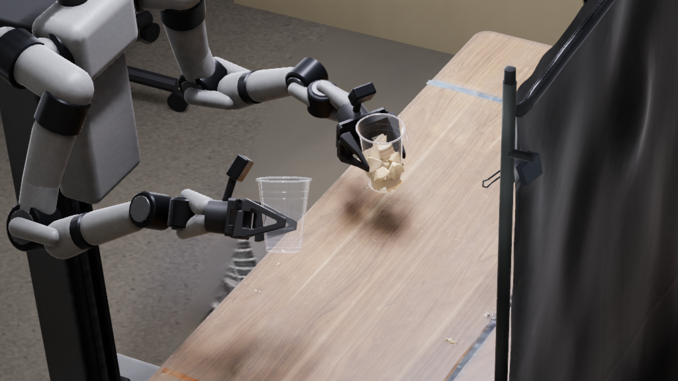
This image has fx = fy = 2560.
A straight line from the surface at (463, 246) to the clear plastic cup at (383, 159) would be 0.22 m long.
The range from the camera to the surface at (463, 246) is 4.67 m.
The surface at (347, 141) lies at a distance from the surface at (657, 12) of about 0.85 m.
